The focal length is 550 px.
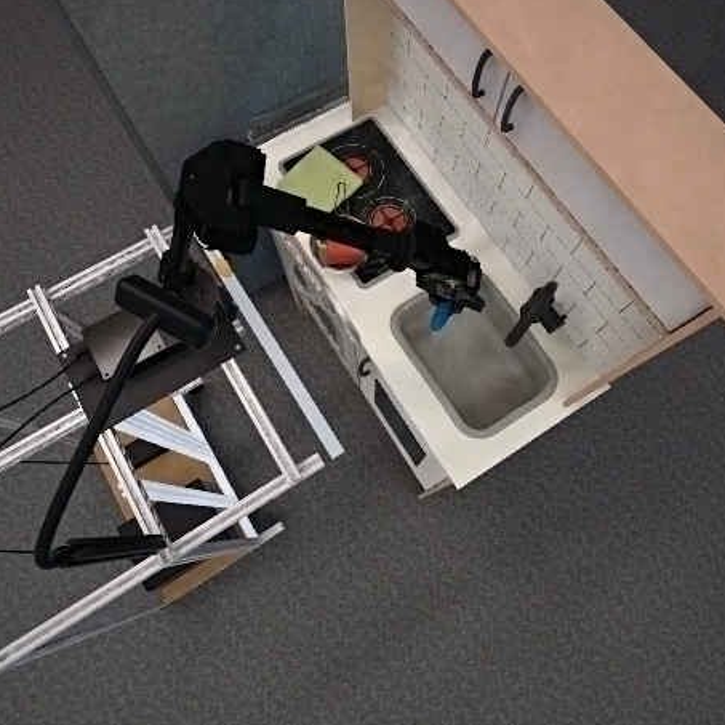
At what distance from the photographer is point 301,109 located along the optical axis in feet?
3.698

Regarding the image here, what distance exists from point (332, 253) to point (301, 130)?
10.84 inches

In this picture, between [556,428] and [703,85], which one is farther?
[703,85]

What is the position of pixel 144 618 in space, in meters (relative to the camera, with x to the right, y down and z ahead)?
(-0.532, 0.626, 1.370)

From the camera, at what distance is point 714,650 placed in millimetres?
1324

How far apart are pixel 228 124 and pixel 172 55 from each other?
18.3 cm

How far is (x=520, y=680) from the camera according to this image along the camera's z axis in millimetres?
1315

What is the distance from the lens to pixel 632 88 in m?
0.447

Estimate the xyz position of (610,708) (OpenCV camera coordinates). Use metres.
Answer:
(0.587, 0.816, 1.295)

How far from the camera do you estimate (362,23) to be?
0.782 m

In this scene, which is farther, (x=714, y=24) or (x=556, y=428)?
(x=714, y=24)

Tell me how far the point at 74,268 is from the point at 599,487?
1610 millimetres

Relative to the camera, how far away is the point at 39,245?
65.43 inches

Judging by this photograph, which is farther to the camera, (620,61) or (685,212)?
(620,61)

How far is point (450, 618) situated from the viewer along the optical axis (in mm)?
1356

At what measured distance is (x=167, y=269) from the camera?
0.654 m

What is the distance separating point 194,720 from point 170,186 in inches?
47.53
